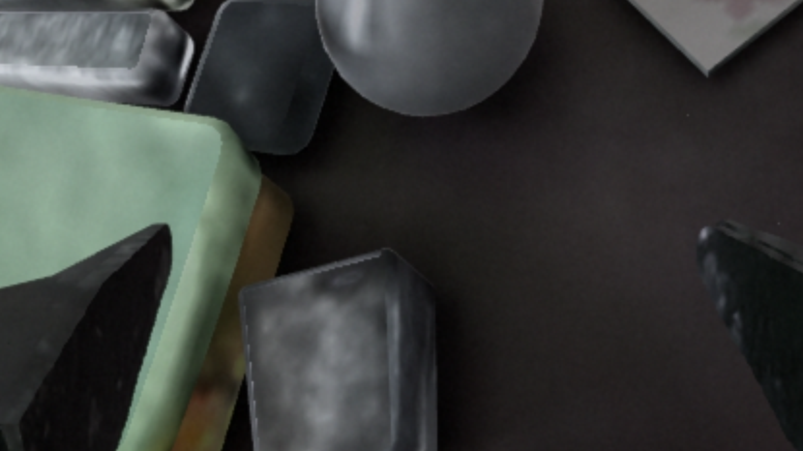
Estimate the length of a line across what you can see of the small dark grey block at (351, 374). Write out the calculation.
Real span ≈ 4.6 cm
Endpoints: (247, 385), (435, 366)
Span in the image = √((435 - 247)² + (385 - 366)²) = 189 px
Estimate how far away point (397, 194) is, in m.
0.235
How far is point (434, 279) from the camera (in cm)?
22.4
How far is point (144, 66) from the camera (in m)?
0.257
